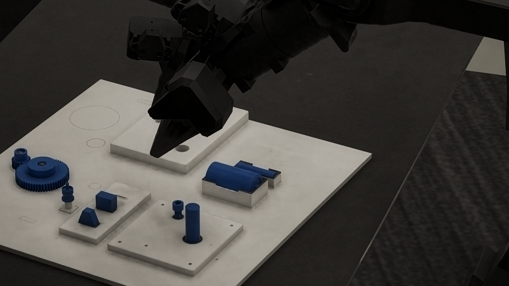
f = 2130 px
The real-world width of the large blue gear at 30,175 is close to 0.2 feet.
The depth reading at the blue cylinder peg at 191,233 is 7.7 feet.
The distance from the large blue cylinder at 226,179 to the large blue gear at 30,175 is 0.8 feet.
